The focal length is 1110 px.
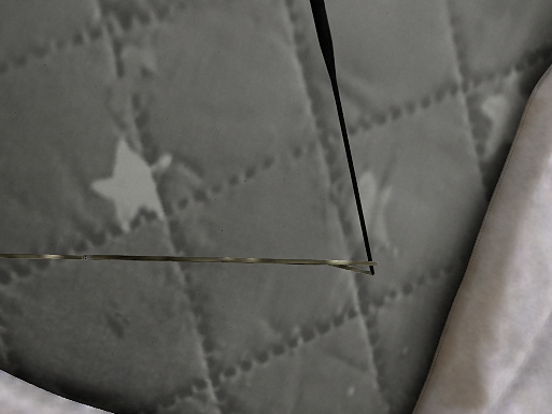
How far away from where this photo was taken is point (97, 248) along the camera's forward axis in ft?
0.982

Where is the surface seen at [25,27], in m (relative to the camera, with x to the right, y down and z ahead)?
(-0.064, -0.046, 0.282)

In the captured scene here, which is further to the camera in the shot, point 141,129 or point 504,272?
point 504,272

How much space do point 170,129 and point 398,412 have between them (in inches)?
4.66

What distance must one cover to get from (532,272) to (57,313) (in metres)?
0.145

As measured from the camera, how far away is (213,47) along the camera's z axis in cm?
30.4

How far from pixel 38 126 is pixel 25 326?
0.053 meters

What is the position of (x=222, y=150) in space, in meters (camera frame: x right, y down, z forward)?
(-0.015, -0.016, 0.310)

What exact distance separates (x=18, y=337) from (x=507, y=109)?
0.538 feet

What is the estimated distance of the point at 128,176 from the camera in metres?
0.300

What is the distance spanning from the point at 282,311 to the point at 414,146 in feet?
0.210

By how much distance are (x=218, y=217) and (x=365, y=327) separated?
6.1 cm

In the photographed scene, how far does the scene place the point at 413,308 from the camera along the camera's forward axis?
344 millimetres

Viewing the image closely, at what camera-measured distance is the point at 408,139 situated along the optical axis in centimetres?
33.4

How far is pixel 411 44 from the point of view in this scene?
329 mm

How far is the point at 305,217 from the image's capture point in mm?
324

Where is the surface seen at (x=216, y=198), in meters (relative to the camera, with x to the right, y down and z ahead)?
(-0.017, -0.002, 0.311)

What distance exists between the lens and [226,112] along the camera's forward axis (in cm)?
30.8

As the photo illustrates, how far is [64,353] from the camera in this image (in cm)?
30.0

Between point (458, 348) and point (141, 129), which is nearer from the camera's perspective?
point (141, 129)
